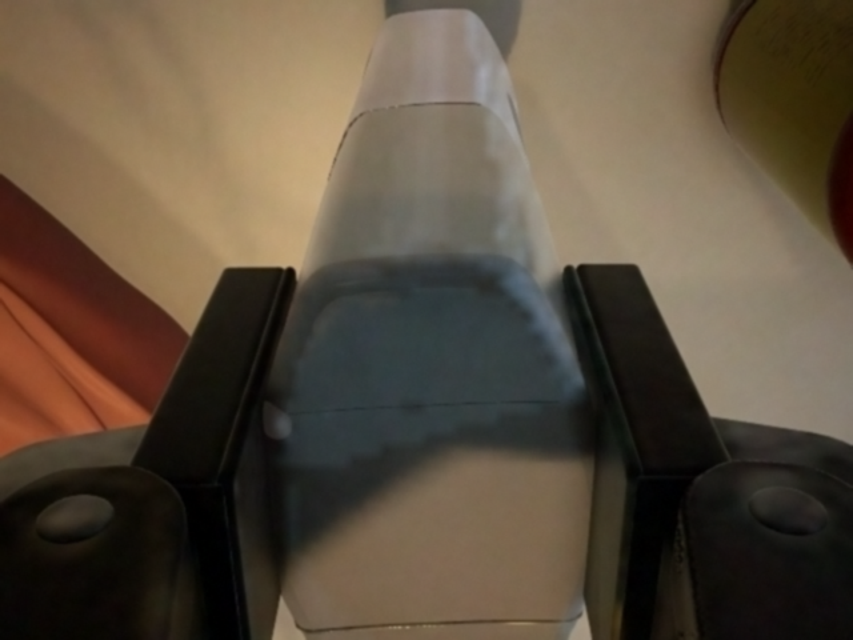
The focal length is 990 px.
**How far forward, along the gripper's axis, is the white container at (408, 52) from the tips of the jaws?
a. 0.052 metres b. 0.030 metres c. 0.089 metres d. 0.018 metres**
a

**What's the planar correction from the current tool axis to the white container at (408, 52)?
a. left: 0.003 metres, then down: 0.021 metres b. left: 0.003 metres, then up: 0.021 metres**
b

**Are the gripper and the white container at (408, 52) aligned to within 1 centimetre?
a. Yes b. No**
b

